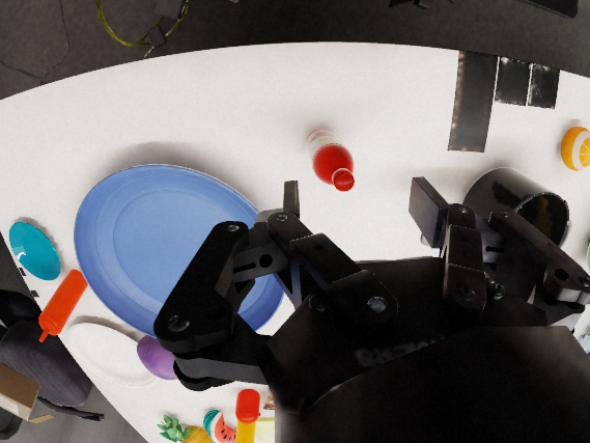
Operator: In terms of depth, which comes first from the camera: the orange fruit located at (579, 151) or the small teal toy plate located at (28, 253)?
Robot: orange fruit
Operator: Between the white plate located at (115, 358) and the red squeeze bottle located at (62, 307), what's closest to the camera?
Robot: red squeeze bottle
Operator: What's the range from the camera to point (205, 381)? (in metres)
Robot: 0.084
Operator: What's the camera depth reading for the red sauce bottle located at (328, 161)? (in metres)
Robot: 0.231
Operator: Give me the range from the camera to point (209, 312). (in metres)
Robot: 0.081
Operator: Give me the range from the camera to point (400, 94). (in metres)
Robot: 0.278
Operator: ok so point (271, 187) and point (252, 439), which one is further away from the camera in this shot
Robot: point (252, 439)
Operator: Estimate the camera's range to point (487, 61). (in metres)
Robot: 0.258
